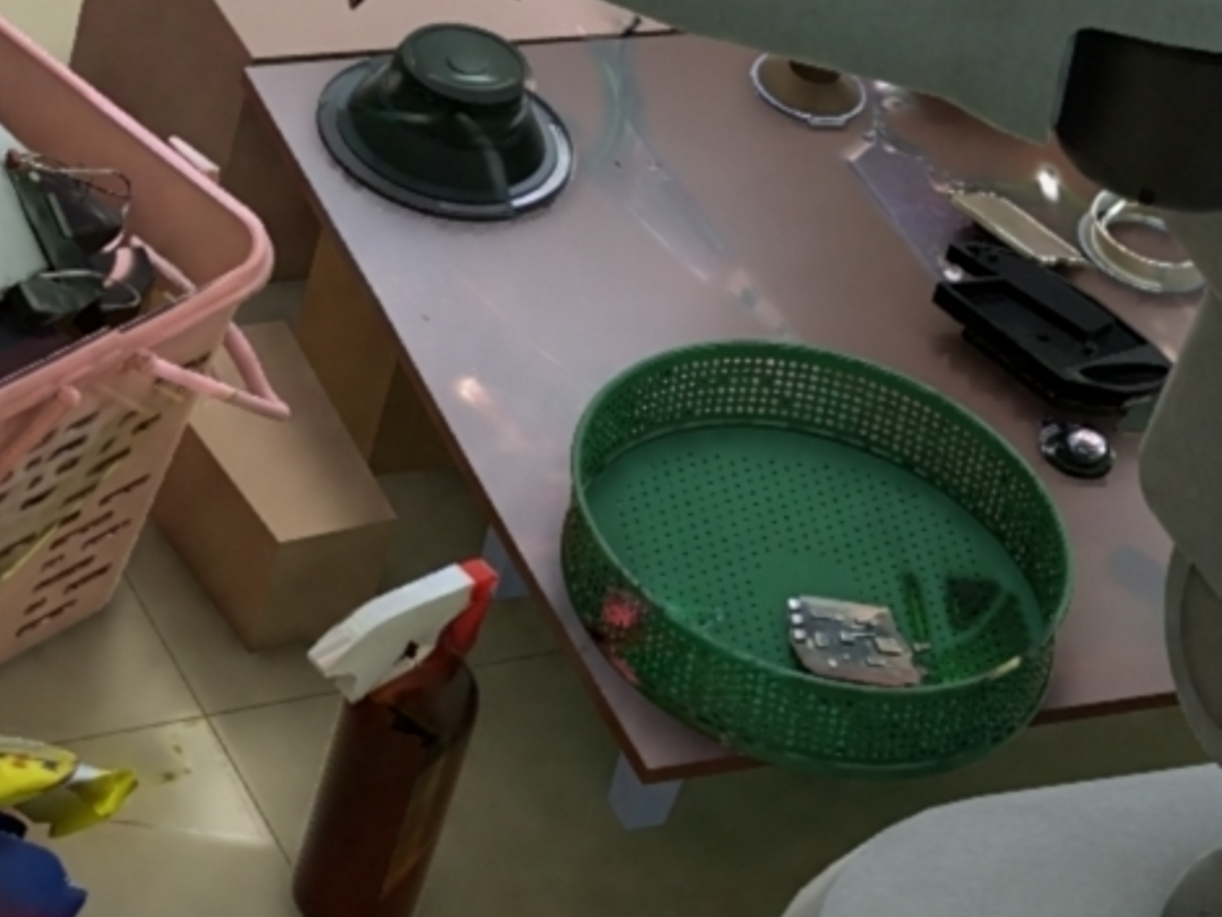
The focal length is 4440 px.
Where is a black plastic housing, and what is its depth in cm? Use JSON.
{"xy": [1035, 300], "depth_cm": 255.3}
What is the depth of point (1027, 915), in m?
2.081
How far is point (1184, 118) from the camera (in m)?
1.778
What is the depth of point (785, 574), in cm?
235.8
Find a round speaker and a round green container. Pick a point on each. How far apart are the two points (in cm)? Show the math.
Round speaker: at (462, 110), depth: about 254.7 cm
Round green container: at (866, 728), depth: about 224.2 cm
Offset across the image: about 37.2 cm
Depth offset = 254.7 - 224.2 = 30.5 cm
Straight-line distance = sqrt(offset across the image^2 + depth offset^2) = sqrt(37.2^2 + 30.5^2) = 48.1 cm
